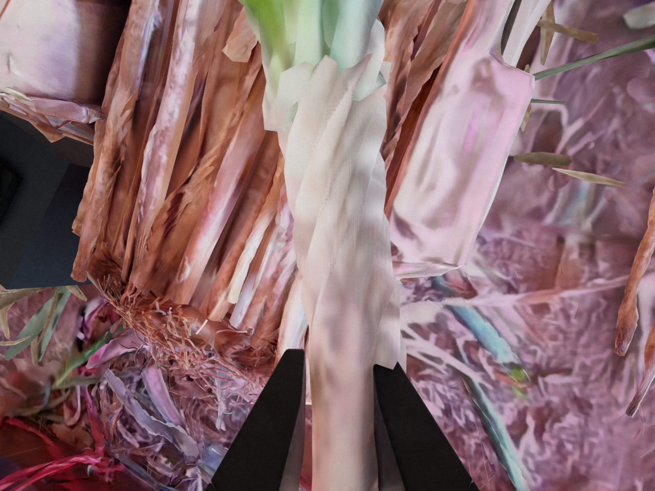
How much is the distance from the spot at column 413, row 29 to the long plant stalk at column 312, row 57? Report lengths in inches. About 6.7 inches
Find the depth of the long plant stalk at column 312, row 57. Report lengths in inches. About 4.2 inches
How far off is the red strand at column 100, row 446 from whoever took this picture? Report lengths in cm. About 53.5 centimeters
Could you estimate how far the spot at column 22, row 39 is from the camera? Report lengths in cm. About 28.4 centimeters
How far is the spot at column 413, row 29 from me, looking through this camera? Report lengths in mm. About 253 millimeters
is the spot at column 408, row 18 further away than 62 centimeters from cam No
